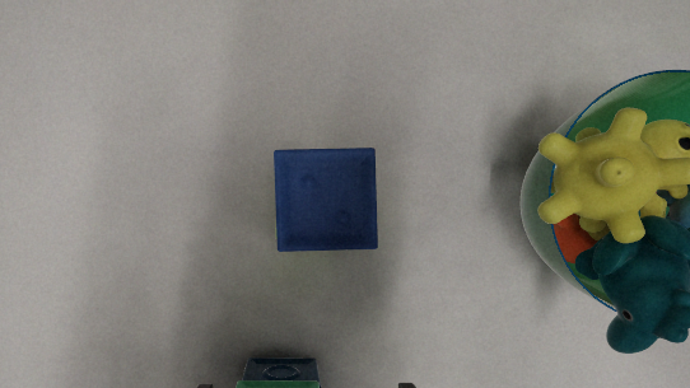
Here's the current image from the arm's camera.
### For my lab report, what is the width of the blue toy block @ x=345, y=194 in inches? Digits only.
2.1

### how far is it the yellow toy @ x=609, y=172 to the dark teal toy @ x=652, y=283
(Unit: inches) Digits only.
2.7

